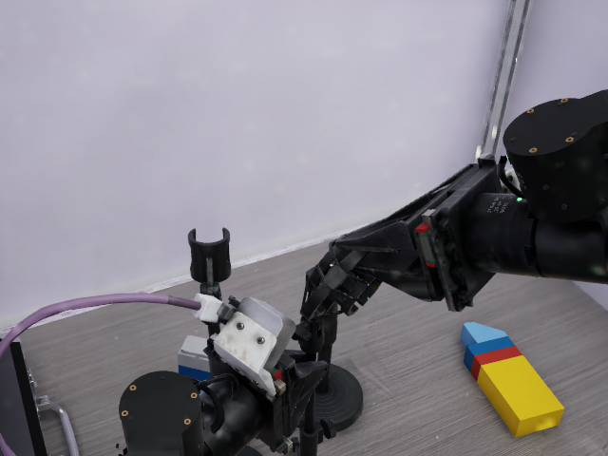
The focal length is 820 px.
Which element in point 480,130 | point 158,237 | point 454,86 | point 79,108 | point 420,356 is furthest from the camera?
point 480,130

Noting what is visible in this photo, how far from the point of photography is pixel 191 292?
1211mm

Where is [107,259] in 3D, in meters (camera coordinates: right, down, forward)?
(-0.285, 0.046, 1.186)

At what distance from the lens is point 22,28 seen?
94.1cm

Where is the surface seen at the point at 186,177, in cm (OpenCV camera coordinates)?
(-16.9, -7.3, 117.2)

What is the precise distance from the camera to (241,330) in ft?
2.015

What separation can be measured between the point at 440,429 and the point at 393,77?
54.0 cm

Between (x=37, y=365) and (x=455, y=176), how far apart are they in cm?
69.0

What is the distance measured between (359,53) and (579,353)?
1.746 feet

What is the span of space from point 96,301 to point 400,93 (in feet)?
2.672

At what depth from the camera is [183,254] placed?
4.101ft

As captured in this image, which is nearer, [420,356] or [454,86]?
[420,356]

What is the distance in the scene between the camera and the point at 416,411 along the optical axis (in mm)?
1045

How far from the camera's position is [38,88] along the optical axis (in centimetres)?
99.1

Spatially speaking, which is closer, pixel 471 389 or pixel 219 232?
pixel 471 389

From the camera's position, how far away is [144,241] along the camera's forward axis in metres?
1.200

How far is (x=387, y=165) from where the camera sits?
135.9cm

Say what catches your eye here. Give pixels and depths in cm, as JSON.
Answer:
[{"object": "tall black microphone stand", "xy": [207, 256], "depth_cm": 76.7}]
